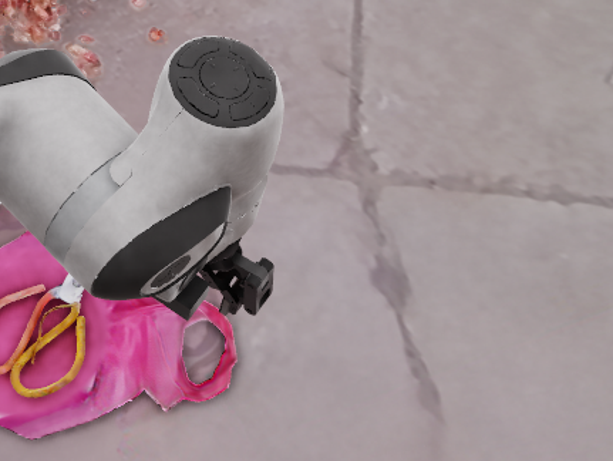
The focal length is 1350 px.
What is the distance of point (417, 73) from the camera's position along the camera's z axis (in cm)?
151.6

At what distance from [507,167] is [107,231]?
29.50 inches

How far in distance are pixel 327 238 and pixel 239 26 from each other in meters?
0.27

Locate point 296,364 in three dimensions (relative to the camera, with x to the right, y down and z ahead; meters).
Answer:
(-0.010, 0.136, 1.358)

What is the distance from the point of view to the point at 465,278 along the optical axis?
1427mm

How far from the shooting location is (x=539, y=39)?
5.116 ft

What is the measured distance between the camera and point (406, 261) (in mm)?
1423

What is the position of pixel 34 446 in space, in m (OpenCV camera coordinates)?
(-0.263, 0.208, 1.282)

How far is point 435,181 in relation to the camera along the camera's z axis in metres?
1.47

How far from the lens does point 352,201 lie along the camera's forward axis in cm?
144.1

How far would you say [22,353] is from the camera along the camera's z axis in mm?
1306

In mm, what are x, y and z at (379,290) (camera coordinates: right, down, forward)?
(75, 63, 1405)

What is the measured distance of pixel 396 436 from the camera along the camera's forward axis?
134.5cm

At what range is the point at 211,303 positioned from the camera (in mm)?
1369
